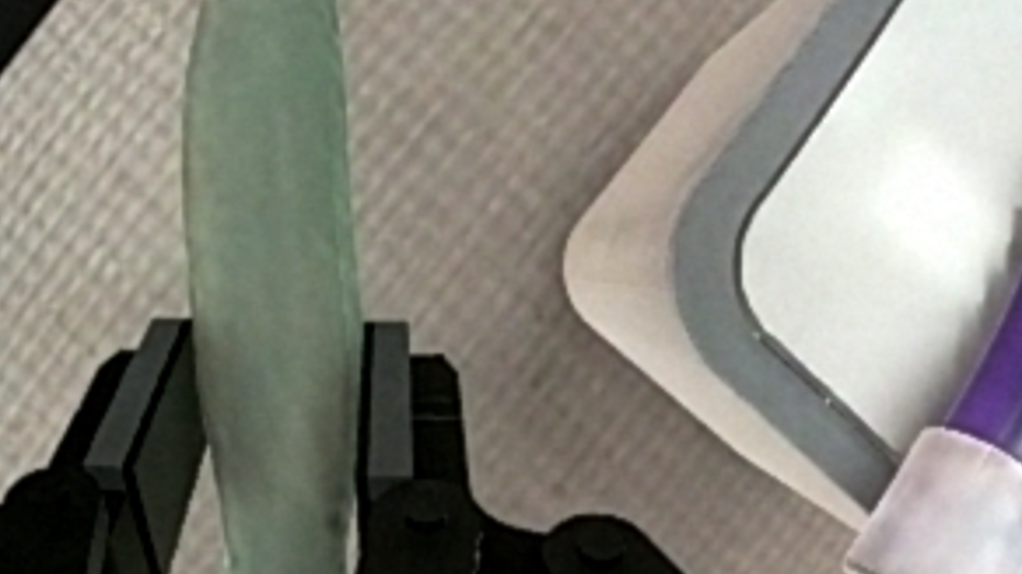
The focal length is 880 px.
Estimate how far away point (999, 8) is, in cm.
15.8
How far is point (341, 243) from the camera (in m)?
0.128
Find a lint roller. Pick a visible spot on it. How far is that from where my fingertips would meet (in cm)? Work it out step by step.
Where the fingertips would meet: pixel (279, 394), depth: about 12.9 cm
Lint roller: pixel (285, 183), depth: about 12.5 cm
Ahead = object depth - fingertip depth = 12.5 - 12.9 = -0.4 cm
Right of the fingertips: about 0.2 cm
Down from the fingertips: about -3.1 cm
Distance = sqrt(ahead^2 + right^2 + down^2) = sqrt((-0.4)^2 + 0.2^2 + (-3.1)^2) = 3.1 cm
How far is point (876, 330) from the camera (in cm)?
15.5
